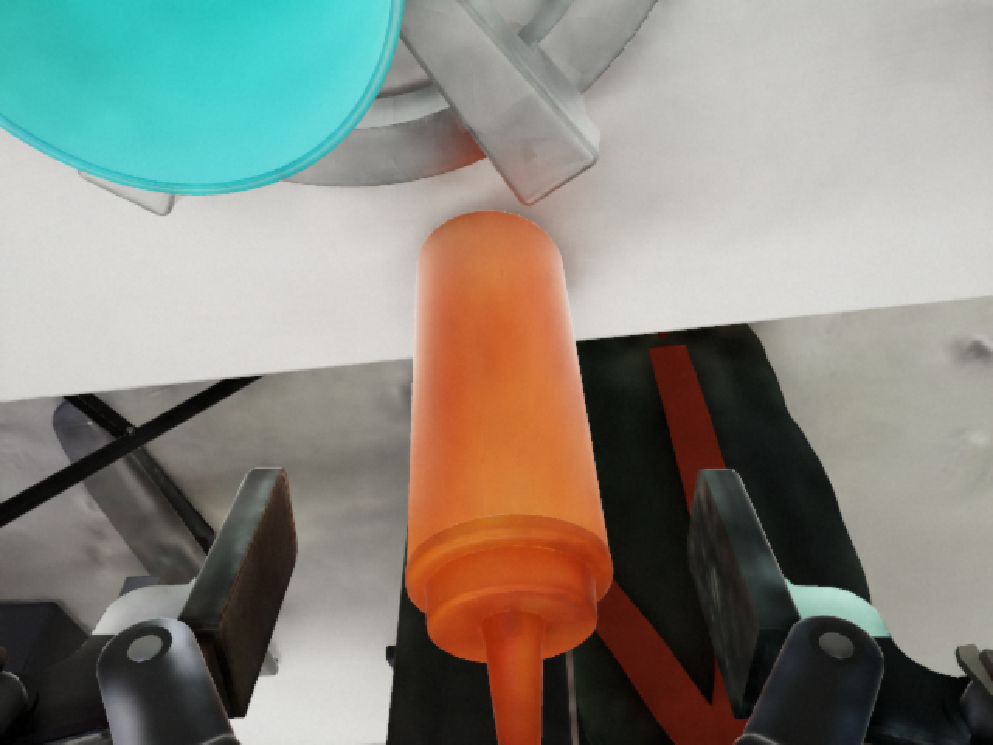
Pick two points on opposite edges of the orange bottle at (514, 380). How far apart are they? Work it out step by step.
Physical size ≈ 3.3 cm
Edge pixels: (412, 388), (580, 375)
Size in the image = √((580 − 412)² + (388 − 375)²) = 169 px
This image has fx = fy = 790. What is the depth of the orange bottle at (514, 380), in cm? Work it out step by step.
Distance = focal length × physical size / size in the image = 790 × 3.3 / 169 = 15.4 cm
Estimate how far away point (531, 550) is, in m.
0.123
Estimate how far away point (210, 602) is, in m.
0.111
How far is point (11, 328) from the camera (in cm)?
20.6
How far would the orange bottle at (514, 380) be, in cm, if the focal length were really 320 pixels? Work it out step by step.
Distance = focal length × physical size / size in the image = 320 × 3.3 / 169 = 6.2 cm
